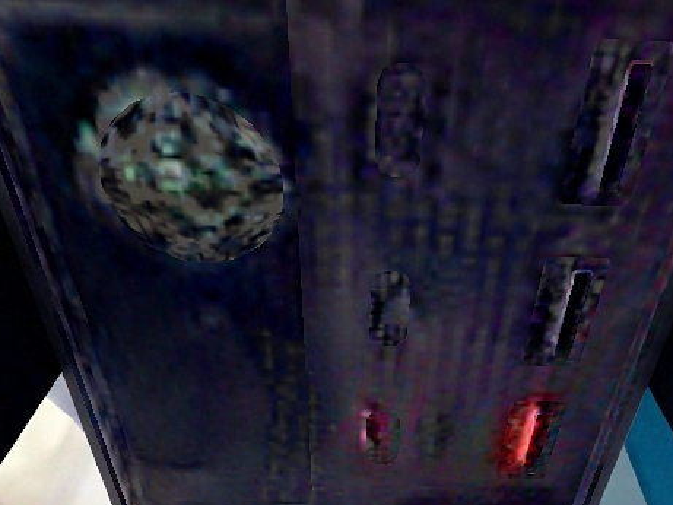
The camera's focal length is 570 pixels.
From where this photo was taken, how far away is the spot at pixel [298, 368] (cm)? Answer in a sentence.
The camera is separated from the spot at pixel [298, 368] by 6.3 cm.
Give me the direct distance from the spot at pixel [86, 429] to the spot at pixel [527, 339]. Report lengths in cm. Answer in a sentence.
Going straight from the spot at pixel [86, 429] to the spot at pixel [527, 339] covers 5.5 cm.
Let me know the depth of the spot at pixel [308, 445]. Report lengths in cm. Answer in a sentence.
The camera sees the spot at pixel [308, 445] at a depth of 7.0 cm.
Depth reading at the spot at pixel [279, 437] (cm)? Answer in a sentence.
The camera sees the spot at pixel [279, 437] at a depth of 6.9 cm.
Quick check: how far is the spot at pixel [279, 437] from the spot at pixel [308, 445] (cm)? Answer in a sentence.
The real-world distance between the spot at pixel [279, 437] and the spot at pixel [308, 445] is approximately 0.4 cm.
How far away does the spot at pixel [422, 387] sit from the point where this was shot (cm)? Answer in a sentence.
The range from the camera to the spot at pixel [422, 387] is 6.4 cm.
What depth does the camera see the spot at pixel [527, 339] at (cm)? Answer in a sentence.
The spot at pixel [527, 339] appears at a camera distance of 5.9 cm.
